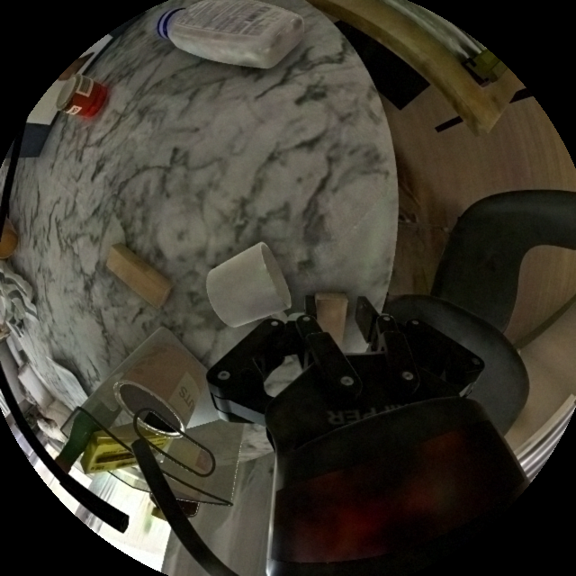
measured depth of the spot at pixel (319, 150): 5.4 inches
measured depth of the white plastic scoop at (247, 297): 5.1 inches
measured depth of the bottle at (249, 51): 3.3 inches
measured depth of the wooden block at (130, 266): 6.3 inches
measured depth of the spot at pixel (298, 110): 5.0 inches
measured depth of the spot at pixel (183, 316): 7.5 inches
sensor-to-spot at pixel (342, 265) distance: 6.6 inches
